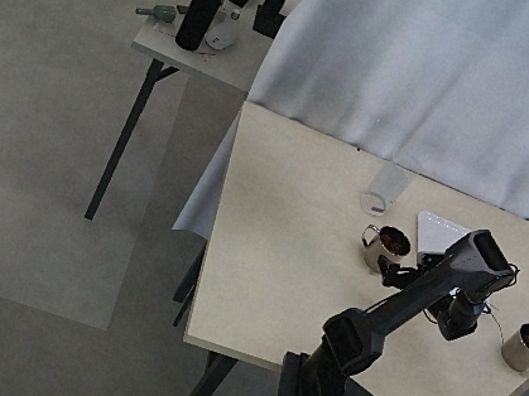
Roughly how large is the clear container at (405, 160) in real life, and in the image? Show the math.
Real span: about 18.4 cm
Edges: (364, 209), (414, 152)
Apparent span = sqrt((414 - 364)^2 + (209 - 152)^2) = 76 px
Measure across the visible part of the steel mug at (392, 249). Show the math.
Real span: about 10.2 cm
Edges: (365, 249), (410, 249)
Apparent span = 410 - 365 = 45 px
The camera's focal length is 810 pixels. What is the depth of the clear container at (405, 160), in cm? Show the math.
Distance = focal length * real span / apparent span = 810 * 18.4 / 76 = 196.1 cm
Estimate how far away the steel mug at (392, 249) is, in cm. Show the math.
Distance = focal length * real span / apparent span = 810 * 10.2 / 45 = 183.6 cm
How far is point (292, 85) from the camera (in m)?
1.985
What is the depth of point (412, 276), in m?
1.682
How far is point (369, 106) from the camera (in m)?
2.018
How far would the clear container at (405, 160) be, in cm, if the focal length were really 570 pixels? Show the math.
Distance = focal length * real span / apparent span = 570 * 18.4 / 76 = 138.0 cm
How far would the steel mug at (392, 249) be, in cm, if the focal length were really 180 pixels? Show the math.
Distance = focal length * real span / apparent span = 180 * 10.2 / 45 = 40.8 cm
